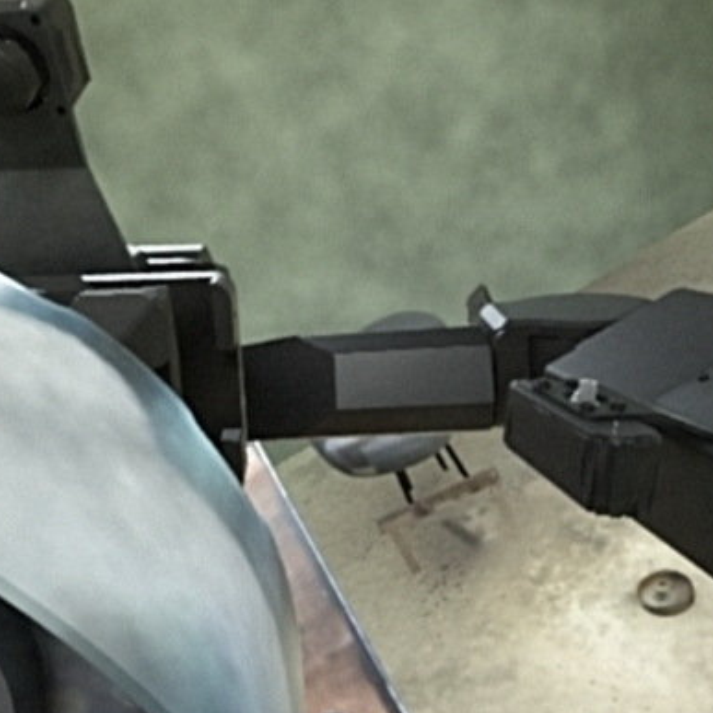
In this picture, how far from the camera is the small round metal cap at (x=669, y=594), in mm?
Approx. 1711mm.
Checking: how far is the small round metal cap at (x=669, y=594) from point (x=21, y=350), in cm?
Approx. 193.6cm.
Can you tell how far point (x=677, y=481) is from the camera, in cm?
Approx. 36.6cm.
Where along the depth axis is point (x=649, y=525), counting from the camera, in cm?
Approx. 43.7cm.
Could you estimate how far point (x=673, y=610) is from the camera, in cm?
Approx. 168.6cm.
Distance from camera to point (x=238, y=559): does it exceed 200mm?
No.
